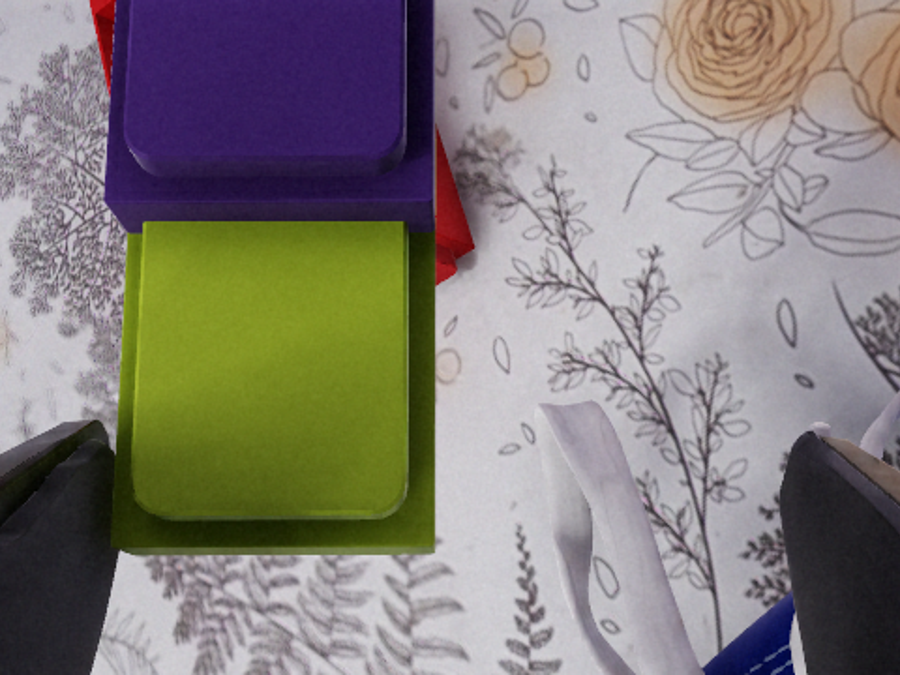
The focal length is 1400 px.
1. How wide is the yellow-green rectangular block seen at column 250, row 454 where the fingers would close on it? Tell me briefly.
32 millimeters wide.
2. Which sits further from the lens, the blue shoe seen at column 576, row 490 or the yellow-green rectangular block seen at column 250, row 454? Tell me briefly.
The blue shoe is further.
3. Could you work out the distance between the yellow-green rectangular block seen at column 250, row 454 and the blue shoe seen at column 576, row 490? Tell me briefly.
Looks like 117 millimeters.
